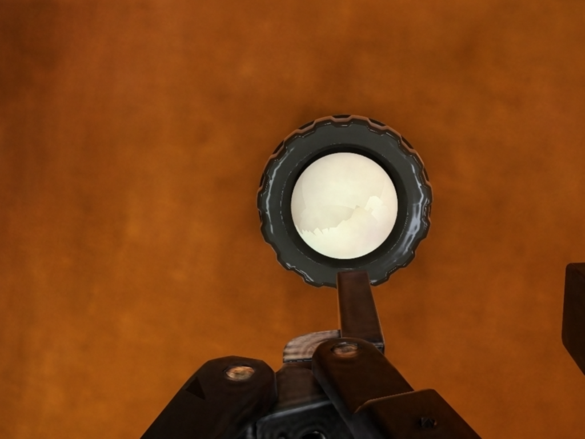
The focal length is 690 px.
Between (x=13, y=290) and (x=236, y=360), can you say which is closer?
(x=236, y=360)

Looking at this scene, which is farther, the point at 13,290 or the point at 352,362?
the point at 13,290

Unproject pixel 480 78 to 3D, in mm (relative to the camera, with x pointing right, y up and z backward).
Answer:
(76, 57, -281)

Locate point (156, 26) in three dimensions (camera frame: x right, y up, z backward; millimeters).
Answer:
(-57, 81, -289)

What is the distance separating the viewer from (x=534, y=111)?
28.2cm

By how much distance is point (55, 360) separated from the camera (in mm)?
315

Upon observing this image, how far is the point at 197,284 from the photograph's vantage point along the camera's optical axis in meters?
0.302

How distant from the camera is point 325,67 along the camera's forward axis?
0.285 metres

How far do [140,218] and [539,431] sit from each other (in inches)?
7.70

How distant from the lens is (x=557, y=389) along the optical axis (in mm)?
297

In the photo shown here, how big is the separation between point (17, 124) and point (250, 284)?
12.6 cm

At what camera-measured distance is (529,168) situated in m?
0.285

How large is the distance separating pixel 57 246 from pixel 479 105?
0.630 ft

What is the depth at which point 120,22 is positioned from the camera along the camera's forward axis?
291 mm

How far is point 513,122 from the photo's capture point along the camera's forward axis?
28.3 centimetres

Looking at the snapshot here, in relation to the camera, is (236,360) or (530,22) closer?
(236,360)

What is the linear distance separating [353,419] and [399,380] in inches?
0.46
